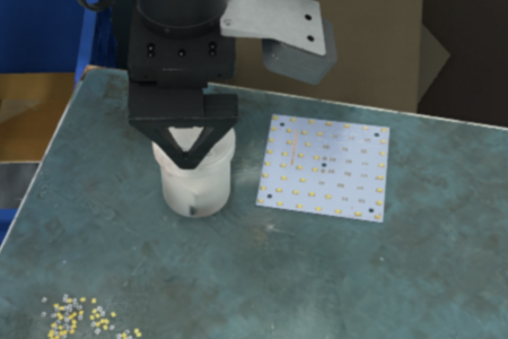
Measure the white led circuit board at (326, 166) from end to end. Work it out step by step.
Actual size ≈ 9.9 cm
Endpoints: (264, 158), (385, 175)
Size in pixels = √((385 − 264)² + (175 − 158)²) = 122 px
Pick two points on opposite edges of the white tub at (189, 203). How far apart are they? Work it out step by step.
Actual size ≈ 5.3 cm
Endpoints: (163, 193), (230, 188)
Size in pixels = √((230 − 163)² + (193 − 188)²) = 67 px
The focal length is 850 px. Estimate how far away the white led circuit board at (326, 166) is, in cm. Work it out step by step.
Depth = focal length × actual size / size in pixels = 850 × 9.9 / 122 = 69.0 cm
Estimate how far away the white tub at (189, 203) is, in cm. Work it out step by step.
Depth = focal length × actual size / size in pixels = 850 × 5.3 / 67 = 67.2 cm
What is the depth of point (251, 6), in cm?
53.9
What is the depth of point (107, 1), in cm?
54.6
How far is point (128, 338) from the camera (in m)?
0.617
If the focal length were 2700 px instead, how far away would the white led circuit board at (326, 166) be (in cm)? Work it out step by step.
Depth = focal length × actual size / size in pixels = 2700 × 9.9 / 122 = 219.1 cm
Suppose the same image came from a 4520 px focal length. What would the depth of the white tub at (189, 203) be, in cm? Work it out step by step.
Depth = focal length × actual size / size in pixels = 4520 × 5.3 / 67 = 357.6 cm
